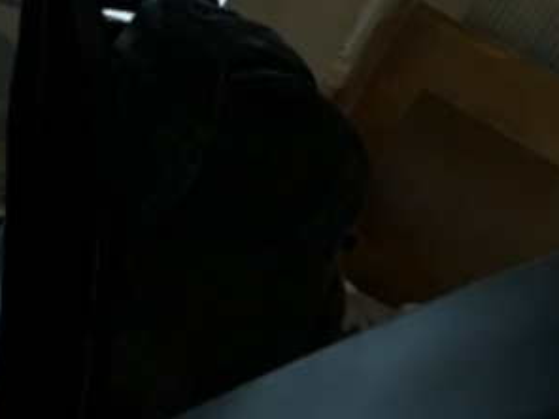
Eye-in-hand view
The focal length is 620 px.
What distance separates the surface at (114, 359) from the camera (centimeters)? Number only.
39.3
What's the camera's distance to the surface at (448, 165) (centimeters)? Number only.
123.2
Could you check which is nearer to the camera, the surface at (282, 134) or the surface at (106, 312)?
surface at (106, 312)
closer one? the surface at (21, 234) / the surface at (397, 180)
surface at (21, 234)
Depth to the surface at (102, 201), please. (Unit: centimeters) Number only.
14.6
